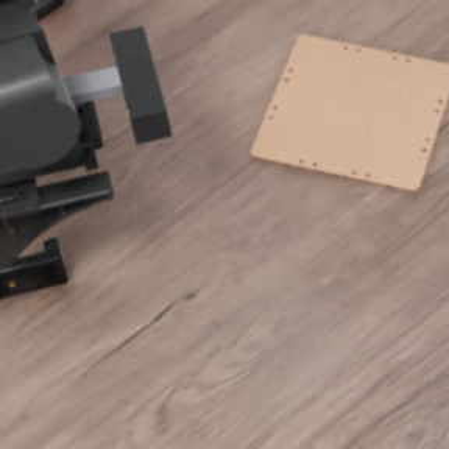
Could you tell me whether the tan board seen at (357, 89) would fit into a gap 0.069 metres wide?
no
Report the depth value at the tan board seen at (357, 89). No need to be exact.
1.4 metres
